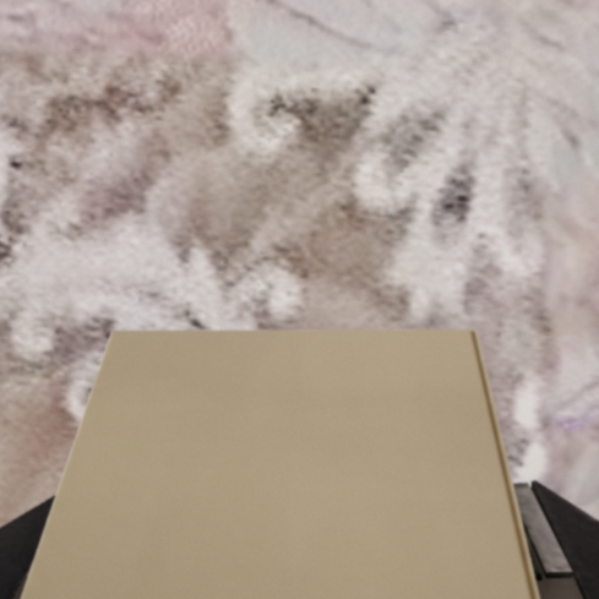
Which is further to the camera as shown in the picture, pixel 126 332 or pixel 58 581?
pixel 126 332

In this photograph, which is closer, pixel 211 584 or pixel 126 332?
pixel 211 584

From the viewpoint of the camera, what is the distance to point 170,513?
95 millimetres

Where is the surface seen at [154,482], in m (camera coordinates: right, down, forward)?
(-0.016, 0.020, 0.099)

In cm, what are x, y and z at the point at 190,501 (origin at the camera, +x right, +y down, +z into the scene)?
(-1.2, 2.2, 9.6)

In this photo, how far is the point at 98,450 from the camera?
0.339 feet

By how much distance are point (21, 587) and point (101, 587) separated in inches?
0.46

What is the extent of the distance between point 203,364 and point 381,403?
0.080ft

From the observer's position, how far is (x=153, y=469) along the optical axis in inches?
3.95

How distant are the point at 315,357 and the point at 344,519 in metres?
0.029

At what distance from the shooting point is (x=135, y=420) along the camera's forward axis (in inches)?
4.23

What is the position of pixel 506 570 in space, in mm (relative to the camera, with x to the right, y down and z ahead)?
(21, 27, 87)

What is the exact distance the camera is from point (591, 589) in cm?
9.0

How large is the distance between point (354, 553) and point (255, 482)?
15 millimetres

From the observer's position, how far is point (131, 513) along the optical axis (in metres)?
0.095

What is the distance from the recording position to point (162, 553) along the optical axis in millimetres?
91

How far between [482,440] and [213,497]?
0.032 meters

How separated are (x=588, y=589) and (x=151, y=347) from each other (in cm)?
6.3

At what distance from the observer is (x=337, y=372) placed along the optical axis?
0.114 metres

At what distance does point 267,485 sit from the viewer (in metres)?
0.098
